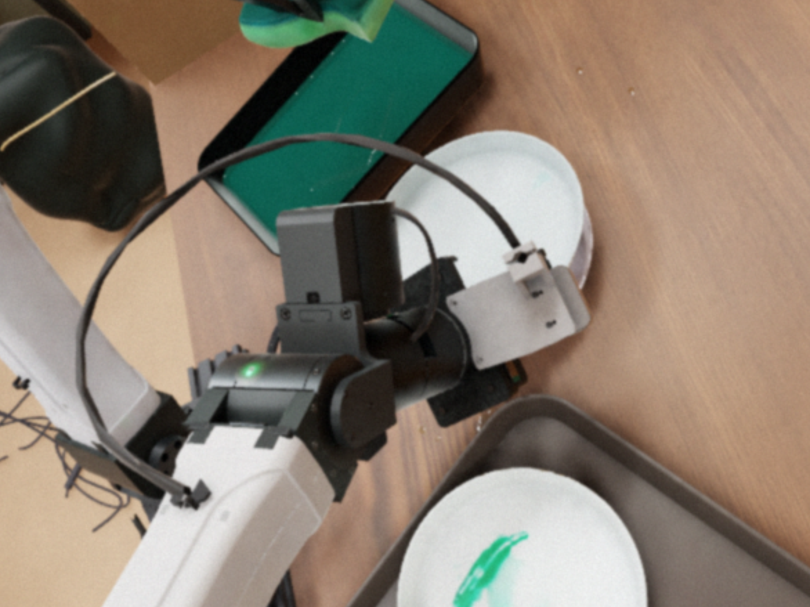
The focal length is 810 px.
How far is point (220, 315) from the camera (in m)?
0.804
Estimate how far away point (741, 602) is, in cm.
53.7
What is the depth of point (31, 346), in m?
0.488
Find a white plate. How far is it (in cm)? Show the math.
Location: (514, 544)
Edge pixels: (398, 602), (646, 602)
Apparent size = 646 - 398 = 248 px
Physical size ~ 18.3 cm
Depth = focal length * physical size / apparent size = 810 * 18.3 / 248 = 59.8 cm
